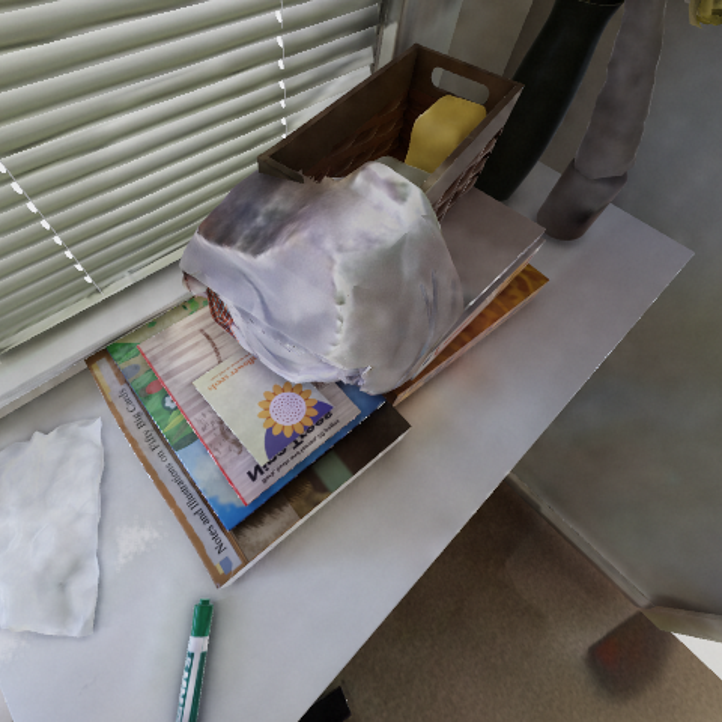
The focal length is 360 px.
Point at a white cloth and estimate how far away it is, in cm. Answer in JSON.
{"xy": [357, 253], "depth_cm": 26.2}
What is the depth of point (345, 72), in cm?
44.2
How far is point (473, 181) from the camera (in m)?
0.48
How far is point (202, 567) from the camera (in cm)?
37.4
